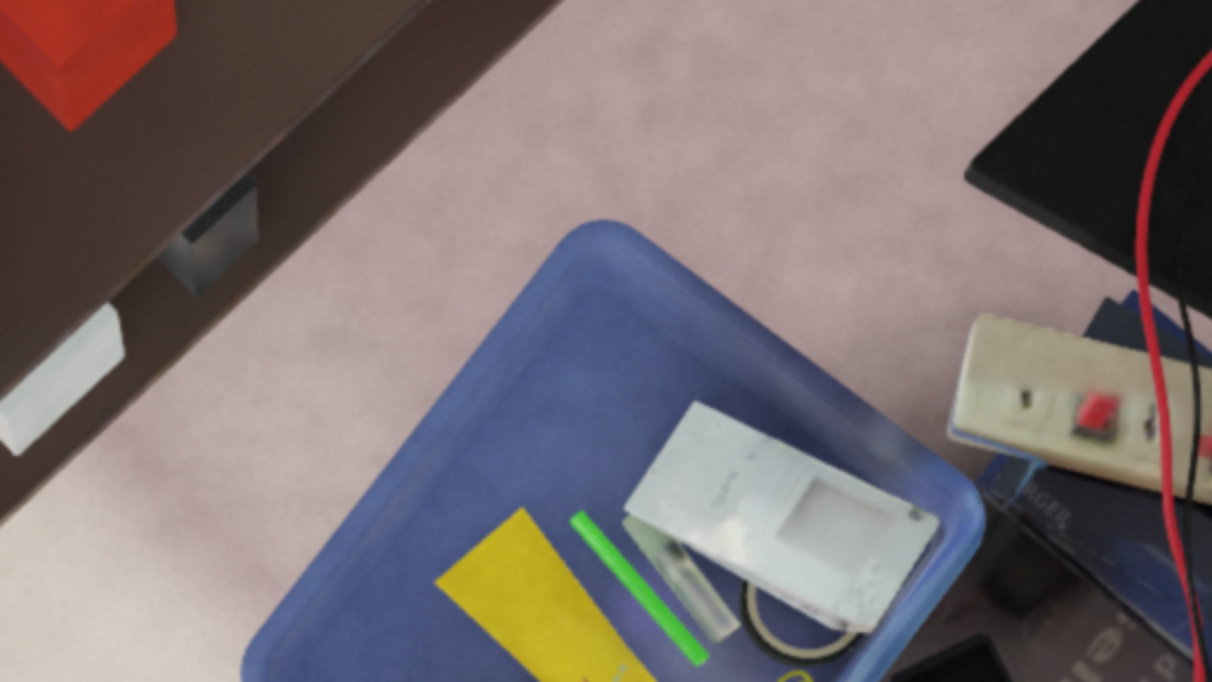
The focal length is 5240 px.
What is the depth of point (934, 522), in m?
2.15
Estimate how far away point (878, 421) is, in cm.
211.6
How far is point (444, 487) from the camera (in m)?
2.16
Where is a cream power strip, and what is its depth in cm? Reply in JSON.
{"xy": [1031, 390], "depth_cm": 212.2}
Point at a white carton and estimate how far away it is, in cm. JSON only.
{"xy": [762, 529], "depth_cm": 214.0}
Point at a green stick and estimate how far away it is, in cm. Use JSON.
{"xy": [611, 553], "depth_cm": 215.2}
